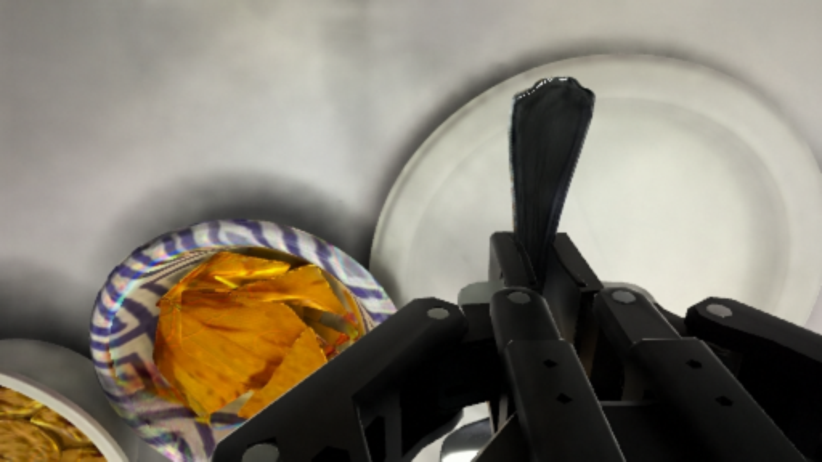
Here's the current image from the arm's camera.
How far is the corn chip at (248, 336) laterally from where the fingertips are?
11 centimetres to the left.
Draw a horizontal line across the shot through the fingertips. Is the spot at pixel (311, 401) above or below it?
Below.
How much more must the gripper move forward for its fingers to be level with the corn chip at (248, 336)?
9 centimetres.
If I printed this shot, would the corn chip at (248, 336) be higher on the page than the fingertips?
No.
